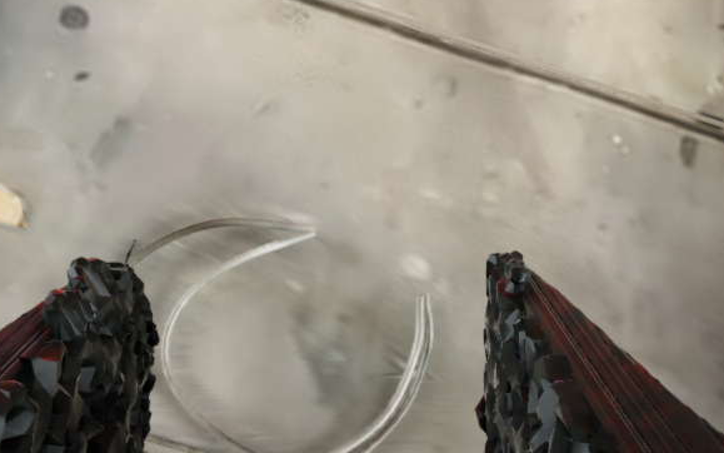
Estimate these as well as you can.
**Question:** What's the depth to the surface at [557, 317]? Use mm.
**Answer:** 74 mm

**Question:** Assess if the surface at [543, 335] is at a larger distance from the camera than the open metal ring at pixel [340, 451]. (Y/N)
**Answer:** N

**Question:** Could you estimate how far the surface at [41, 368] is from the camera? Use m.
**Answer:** 0.066 m

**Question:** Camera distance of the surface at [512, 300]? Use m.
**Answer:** 0.079 m

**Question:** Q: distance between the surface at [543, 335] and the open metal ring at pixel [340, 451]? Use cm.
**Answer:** 14.0 cm

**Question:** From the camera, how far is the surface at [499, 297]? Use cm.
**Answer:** 8.1 cm

